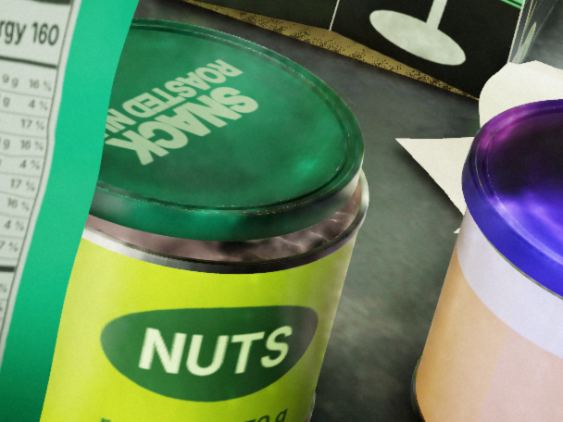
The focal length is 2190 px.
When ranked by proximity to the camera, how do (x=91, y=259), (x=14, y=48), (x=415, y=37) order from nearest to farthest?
(x=14, y=48), (x=91, y=259), (x=415, y=37)

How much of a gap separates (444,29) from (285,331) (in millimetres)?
220

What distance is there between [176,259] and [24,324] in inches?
1.43

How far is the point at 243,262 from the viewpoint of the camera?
18.68 inches

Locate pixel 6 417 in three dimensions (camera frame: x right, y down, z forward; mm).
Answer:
(-59, 45, 472)

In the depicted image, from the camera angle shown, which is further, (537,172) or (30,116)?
(537,172)

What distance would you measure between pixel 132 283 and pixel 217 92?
0.068 metres

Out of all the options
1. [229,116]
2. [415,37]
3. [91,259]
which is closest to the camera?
[91,259]

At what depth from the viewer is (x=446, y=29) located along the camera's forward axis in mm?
690

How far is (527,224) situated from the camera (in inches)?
19.74

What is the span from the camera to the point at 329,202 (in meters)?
0.493

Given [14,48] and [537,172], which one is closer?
[14,48]

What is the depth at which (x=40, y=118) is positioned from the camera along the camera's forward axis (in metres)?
0.438

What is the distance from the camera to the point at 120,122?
1.647 ft

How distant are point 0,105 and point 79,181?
0.022 m

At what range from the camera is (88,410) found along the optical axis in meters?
0.495

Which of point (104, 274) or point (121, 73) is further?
point (121, 73)

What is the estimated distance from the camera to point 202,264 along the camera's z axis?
471mm

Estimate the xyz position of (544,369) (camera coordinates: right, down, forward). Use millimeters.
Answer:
(60, 37, 504)

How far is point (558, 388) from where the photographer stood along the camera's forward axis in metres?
0.504

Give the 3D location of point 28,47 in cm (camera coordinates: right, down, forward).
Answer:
(-5.0, -3.2, 43.0)

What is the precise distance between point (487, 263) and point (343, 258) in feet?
0.116

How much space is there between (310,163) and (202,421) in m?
0.064
